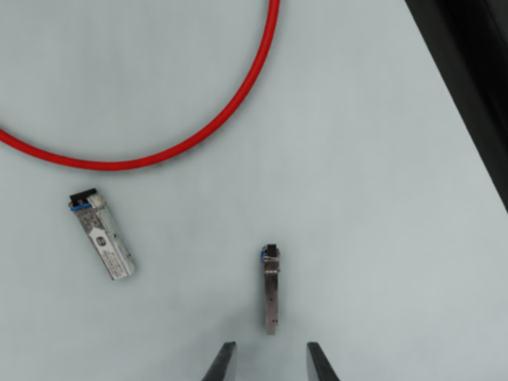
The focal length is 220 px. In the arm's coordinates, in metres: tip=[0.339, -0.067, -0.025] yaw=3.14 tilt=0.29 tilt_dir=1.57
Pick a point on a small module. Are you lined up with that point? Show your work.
Small module: at (273, 292)
Going straight down, the gripper lands at: (271, 318)
Offset right in the image ~ 0.000 m
Offset up in the image ~ 0.019 m
Image right, in the arm's axes = (cos(yaw), sin(yaw)) = (cos(3.14), sin(3.14)) = (-1.000, 0.002)
Image up, in the arm's axes = (-sin(yaw), cos(yaw)) = (-0.002, -1.000)
Move = offset right * image right + offset up * image up = 0.000 * (-1.000, 0.002) + 0.019 * (-0.002, -1.000) = (0.000, -0.019) m
New position = tip + move = (0.339, -0.067) + (0.000, -0.019) = (0.339, -0.086) m
Length of the move = sqrt(0.000**2 + (-0.019)**2) = 0.019 m
Lined up (within 0.02 m)? 0.019 < 0.02, so yes
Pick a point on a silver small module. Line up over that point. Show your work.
Silver small module: at (97, 213)
Going straight down, the gripper lands at: (271, 318)
Offset right in the image ~ -0.106 m
Offset up in the image ~ 0.071 m
Image right, in the arm's axes = (cos(yaw), sin(yaw)) = (cos(3.14), sin(3.14)) = (-1.000, 0.002)
Image up, in the arm's axes = (-sin(yaw), cos(yaw)) = (-0.002, -1.000)
Move = offset right * image right + offset up * image up = -0.106 * (-1.000, 0.002) + 0.071 * (-0.002, -1.000) = (0.106, -0.071) m
New position = tip + move = (0.339, -0.067) + (0.106, -0.071) = (0.445, -0.138) m
Length of the move = sqrt(0.106**2 + (-0.071)**2) = 0.128 m
Lined up already (within 0.02 m)? 0.128 >= 0.02, so no
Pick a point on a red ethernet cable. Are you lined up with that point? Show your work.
Red ethernet cable: at (186, 143)
Going straight down, the gripper lands at: (271, 318)
Offset right in the image ~ -0.050 m
Offset up in the image ~ 0.112 m
Image right, in the arm's axes = (cos(yaw), sin(yaw)) = (cos(3.14), sin(3.14)) = (-1.000, 0.002)
Image up, in the arm's axes = (-sin(yaw), cos(yaw)) = (-0.002, -1.000)
Move = offset right * image right + offset up * image up = -0.050 * (-1.000, 0.002) + 0.112 * (-0.002, -1.000) = (0.050, -0.112) m
New position = tip + move = (0.339, -0.067) + (0.050, -0.112) = (0.389, -0.179) m
Length of the move = sqrt(0.050**2 + (-0.112)**2) = 0.123 m
Lined up (within 0.02 m)? 0.123 >= 0.02, so no
